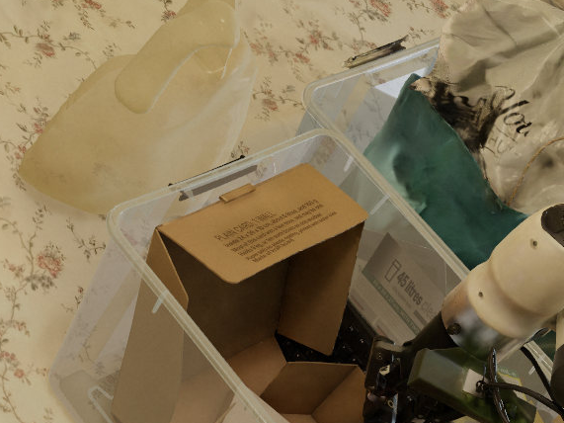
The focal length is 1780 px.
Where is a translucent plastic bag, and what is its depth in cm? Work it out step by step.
Pixel: (120, 108)
Edge pixels: (60, 201), (247, 42)
Apparent span = sqrt((247 - 60)**2 + (201 - 42)**2) = 245 px
Physical span ~ 28.3 cm
Depth = focal length * physical span / apparent span = 1780 * 28.3 / 245 = 205.6 cm
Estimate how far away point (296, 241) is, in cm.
188.5
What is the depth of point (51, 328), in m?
1.997
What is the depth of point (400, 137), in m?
2.201
